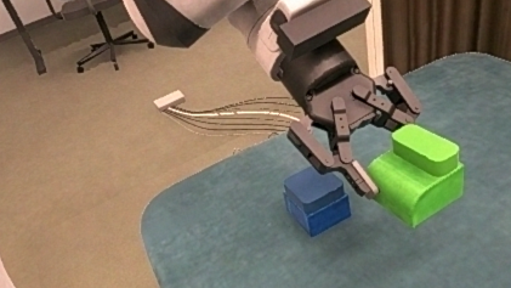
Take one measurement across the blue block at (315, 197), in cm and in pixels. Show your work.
Physical size ≈ 8.3 cm
Edge pixels: (302, 170), (330, 227)
Apparent size = √((330 − 302)² + (227 − 170)²) = 64 px
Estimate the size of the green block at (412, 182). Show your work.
Physical size ≈ 8.2 cm
Edge pixels: (391, 212), (445, 139)
Apparent size = √((445 − 391)² + (212 − 139)²) = 91 px
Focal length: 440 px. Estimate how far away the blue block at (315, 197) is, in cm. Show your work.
Distance = focal length × physical size / apparent size = 440 × 8.3 / 64 = 57.1 cm
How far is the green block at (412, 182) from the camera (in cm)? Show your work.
Distance = focal length × physical size / apparent size = 440 × 8.2 / 91 = 39.6 cm
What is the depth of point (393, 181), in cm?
40.5
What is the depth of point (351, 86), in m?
0.460
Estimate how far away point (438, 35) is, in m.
1.134
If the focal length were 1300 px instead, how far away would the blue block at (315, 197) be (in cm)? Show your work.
Distance = focal length × physical size / apparent size = 1300 × 8.3 / 64 = 168.6 cm
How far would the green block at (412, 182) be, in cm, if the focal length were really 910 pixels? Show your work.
Distance = focal length × physical size / apparent size = 910 × 8.2 / 91 = 82.0 cm
